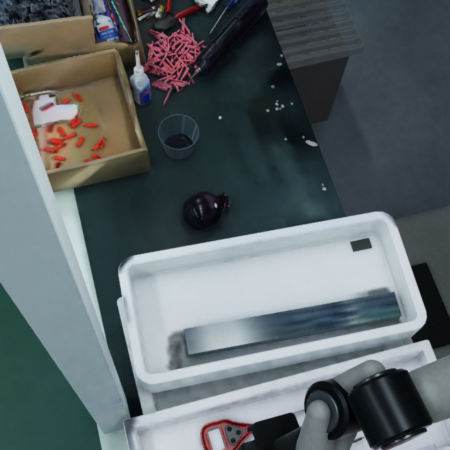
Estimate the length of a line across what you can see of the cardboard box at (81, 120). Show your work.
True size ≈ 20.9 cm
Edge pixels: (64, 58), (99, 182)
Size in pixels = √((99 − 64)² + (182 − 58)²) = 129 px
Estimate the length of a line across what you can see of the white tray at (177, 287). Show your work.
True size ≈ 38.3 cm
Edge pixels: (127, 327), (411, 268)
Size in pixels = √((411 − 127)² + (327 − 268)²) = 290 px
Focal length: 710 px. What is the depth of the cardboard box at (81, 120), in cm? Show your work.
Distance from the camera = focal length × true size / size in pixels = 710 × 20.9 / 129 = 115.0 cm
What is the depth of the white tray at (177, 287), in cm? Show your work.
Distance from the camera = focal length × true size / size in pixels = 710 × 38.3 / 290 = 93.8 cm
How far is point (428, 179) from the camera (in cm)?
203.2
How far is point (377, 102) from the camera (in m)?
2.13
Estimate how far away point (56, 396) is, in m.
1.00
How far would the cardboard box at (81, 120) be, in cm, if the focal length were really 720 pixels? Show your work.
Distance from the camera = focal length × true size / size in pixels = 720 × 20.9 / 129 = 116.7 cm
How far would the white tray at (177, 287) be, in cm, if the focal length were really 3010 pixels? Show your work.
Distance from the camera = focal length × true size / size in pixels = 3010 × 38.3 / 290 = 397.5 cm
